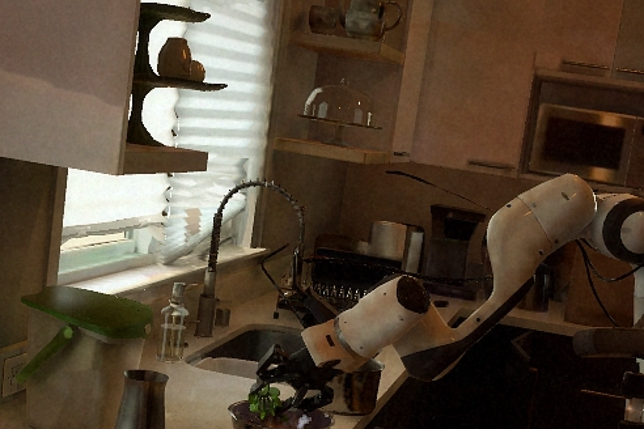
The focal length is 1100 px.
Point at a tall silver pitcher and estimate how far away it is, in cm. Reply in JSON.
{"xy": [136, 424], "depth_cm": 180.7}
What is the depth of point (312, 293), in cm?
182.9
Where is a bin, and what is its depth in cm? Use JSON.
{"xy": [64, 339], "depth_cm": 188.6}
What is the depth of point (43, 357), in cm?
189.1
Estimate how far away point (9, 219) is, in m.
2.037
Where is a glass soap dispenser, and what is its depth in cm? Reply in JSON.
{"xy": [178, 326], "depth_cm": 257.9}
